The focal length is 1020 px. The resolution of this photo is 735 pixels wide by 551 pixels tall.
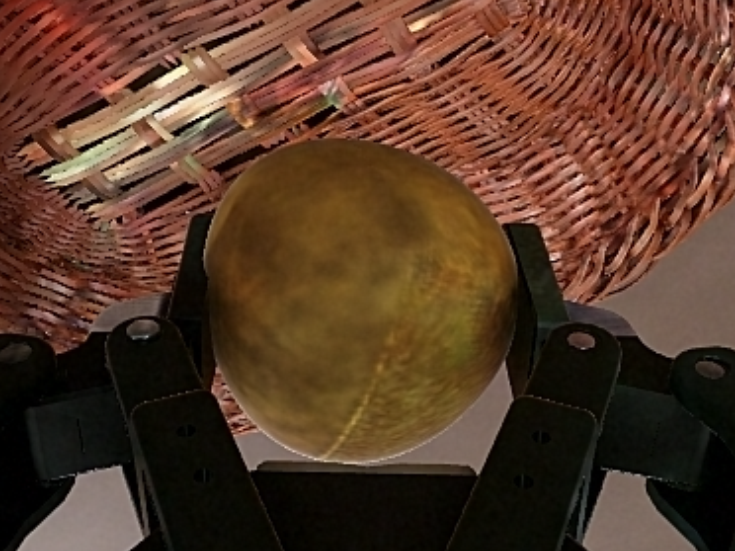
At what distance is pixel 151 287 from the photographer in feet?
1.452

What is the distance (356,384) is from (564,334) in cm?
3.6

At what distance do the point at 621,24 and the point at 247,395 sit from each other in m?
0.231

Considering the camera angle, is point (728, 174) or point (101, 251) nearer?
point (728, 174)

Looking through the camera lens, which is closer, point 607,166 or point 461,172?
point 607,166

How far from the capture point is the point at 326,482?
139 mm

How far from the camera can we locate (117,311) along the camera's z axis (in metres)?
0.176

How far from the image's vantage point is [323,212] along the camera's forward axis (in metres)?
0.165

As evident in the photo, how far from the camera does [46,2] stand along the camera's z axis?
1.090 ft

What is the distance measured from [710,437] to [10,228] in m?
0.327

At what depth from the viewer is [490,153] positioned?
0.416 meters

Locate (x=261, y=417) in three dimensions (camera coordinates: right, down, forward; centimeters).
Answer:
(-1.9, 2.6, 19.0)

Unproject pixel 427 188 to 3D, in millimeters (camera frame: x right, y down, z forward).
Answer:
(10, -15, 172)

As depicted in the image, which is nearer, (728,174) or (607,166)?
(728,174)

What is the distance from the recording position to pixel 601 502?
0.655 meters

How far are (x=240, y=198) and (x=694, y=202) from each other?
226mm

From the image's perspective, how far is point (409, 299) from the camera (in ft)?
0.550

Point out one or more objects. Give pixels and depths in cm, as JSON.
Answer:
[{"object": "greenish-brown kiwi", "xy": [328, 318], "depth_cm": 16.8}]
